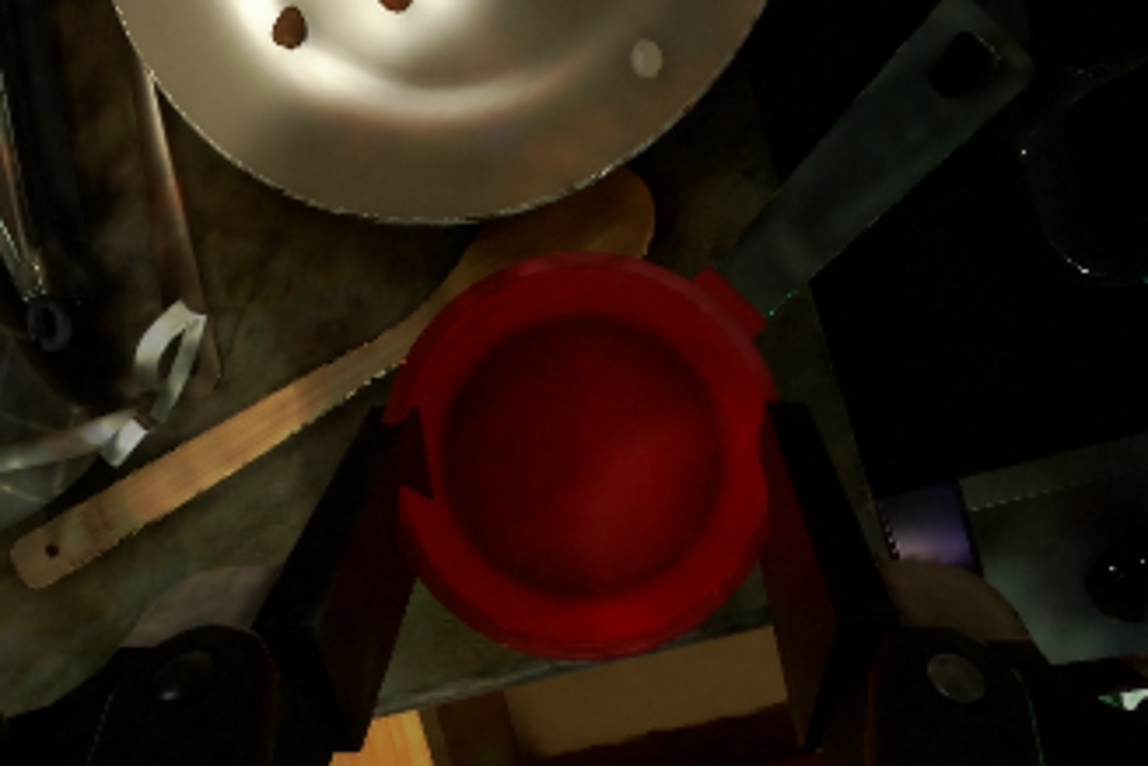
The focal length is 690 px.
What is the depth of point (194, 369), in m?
0.276
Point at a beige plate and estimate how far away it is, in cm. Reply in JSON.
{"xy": [414, 99], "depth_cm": 25.4}
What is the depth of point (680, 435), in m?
0.119
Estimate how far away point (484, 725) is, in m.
0.419
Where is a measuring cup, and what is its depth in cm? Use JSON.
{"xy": [593, 459], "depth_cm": 11.7}
